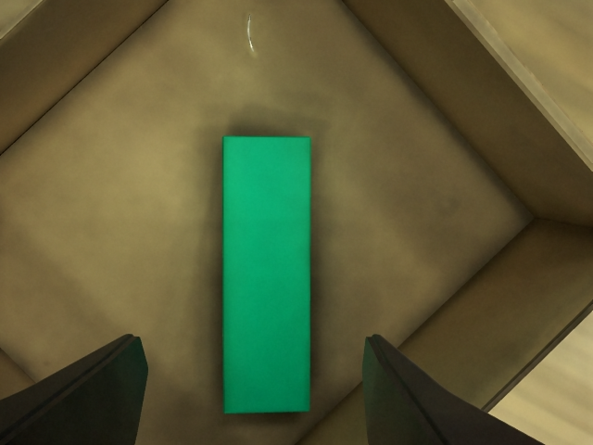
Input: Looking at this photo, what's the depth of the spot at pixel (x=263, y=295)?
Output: 220mm
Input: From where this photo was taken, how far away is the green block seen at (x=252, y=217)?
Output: 218mm
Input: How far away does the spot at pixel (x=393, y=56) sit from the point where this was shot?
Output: 231mm
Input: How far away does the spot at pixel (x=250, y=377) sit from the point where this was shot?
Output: 221mm
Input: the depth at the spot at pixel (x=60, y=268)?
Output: 229mm
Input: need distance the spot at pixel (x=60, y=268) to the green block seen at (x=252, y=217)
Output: 68mm
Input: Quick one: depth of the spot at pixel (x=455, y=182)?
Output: 238mm
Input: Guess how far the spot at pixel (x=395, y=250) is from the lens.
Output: 238mm
